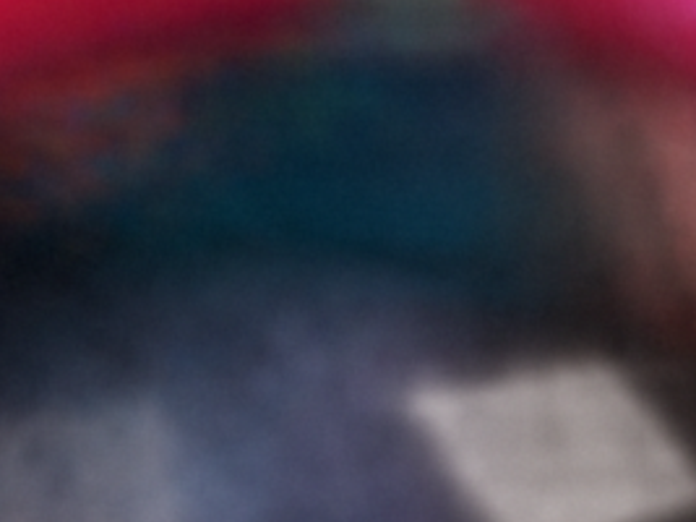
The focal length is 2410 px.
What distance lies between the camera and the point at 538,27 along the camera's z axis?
0.269 ft

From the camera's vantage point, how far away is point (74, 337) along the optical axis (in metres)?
0.080

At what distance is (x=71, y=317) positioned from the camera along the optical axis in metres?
0.080

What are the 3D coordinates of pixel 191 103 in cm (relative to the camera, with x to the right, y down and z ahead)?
(-0.5, -0.5, 8.1)

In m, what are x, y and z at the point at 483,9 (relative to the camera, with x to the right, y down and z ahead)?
(0.005, -0.009, 0.082)

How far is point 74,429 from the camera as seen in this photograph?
80mm

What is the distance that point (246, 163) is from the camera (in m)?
0.079

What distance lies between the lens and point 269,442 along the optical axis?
7.7 centimetres

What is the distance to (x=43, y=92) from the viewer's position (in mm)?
83

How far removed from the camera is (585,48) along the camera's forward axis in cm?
8.2

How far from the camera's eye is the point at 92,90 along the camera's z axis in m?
0.083
